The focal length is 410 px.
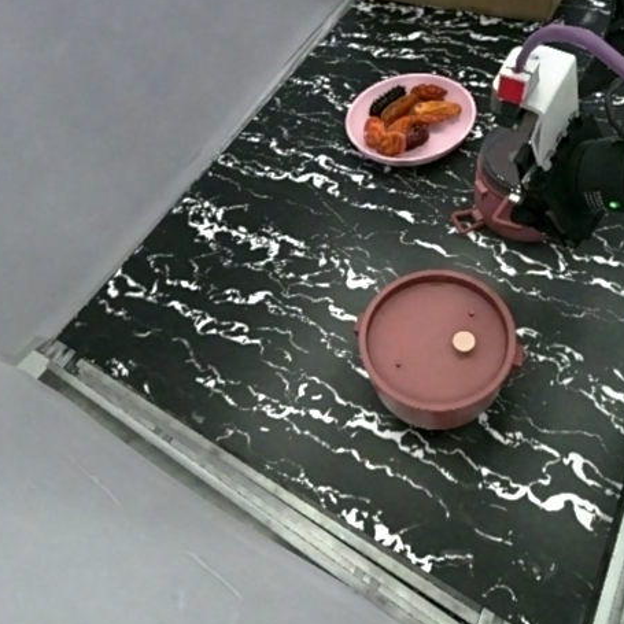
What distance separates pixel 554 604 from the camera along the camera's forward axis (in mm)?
319

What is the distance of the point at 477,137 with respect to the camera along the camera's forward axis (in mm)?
603

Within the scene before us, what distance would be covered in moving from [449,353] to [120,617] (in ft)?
0.96

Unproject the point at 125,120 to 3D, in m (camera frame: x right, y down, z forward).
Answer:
(-0.241, -0.262, 0.624)

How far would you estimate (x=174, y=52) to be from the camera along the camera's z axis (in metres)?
0.65

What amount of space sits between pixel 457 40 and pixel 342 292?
1.838ft

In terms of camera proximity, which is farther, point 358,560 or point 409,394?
point 358,560

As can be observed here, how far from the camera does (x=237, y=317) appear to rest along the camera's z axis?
1.843ft

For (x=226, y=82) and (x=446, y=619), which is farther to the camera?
(x=226, y=82)

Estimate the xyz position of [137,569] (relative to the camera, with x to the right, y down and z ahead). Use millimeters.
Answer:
(-100, 159, 267)

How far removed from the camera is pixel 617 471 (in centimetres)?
34.8

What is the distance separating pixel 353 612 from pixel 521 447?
8.68 inches

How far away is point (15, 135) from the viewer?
535 millimetres

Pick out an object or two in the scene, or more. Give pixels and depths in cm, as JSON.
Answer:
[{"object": "pink plate", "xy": [442, 130], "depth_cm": 62.2}]

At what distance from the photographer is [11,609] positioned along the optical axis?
0.620ft

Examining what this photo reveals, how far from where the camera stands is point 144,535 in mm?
322

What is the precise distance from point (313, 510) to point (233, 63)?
0.72 metres

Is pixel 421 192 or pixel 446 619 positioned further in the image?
pixel 421 192
